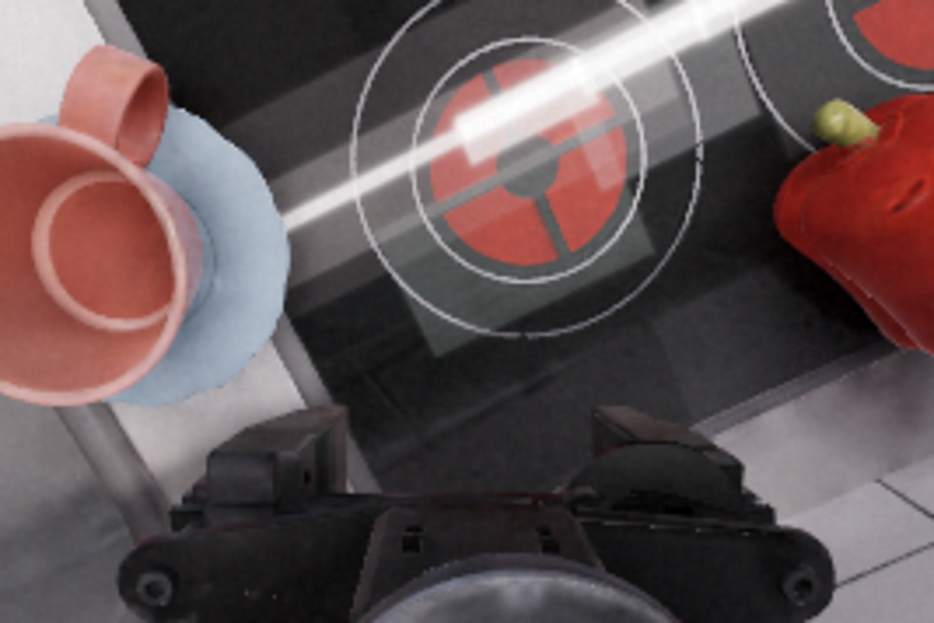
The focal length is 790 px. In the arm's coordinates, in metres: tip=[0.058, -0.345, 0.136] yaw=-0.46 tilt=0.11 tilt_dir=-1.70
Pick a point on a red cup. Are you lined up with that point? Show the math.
Red cup: pixel (12, 229)
Where the gripper would land: (454, 402)
Offset right in the image ≈ -0.107 m
Offset up in the image ≈ 0.049 m
Image right, in the arm's axes = (cos(yaw), sin(yaw)) = (cos(-0.46), sin(-0.46)) = (0.896, -0.444)
Image up, in the arm's axes = (-sin(yaw), cos(yaw)) = (0.444, 0.896)
Move = offset right × image right + offset up × image up = -0.107 × (0.896, -0.444) + 0.049 × (0.444, 0.896) = (-0.074, 0.091) m
Target = tip + move = (0.058, -0.345) + (-0.074, 0.091) = (-0.016, -0.254) m
Distance to move = √((-0.074)² + 0.091²) = 0.117 m
Lined up (within 0.02 m)? 0.117 ≥ 0.02, so no
